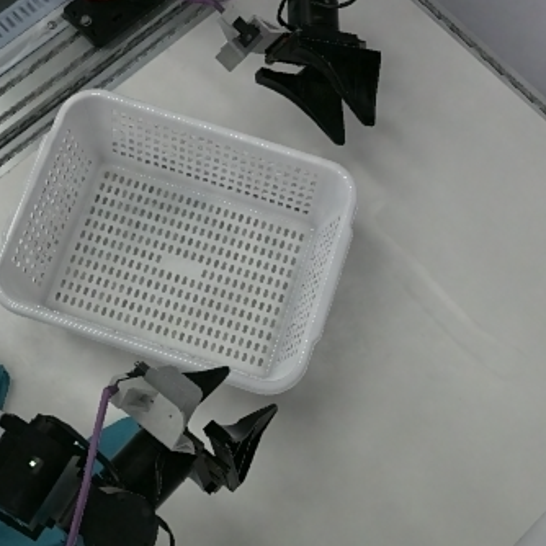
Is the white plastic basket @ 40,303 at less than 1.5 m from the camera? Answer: Yep
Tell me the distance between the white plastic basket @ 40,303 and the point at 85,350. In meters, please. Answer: 0.074
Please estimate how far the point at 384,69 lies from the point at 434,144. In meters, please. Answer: 0.117
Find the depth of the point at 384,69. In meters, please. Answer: 1.237
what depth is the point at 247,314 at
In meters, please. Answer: 1.117
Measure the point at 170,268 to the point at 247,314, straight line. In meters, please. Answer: 0.103
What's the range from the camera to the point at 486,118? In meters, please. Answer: 1.223
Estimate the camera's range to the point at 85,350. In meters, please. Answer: 1.095
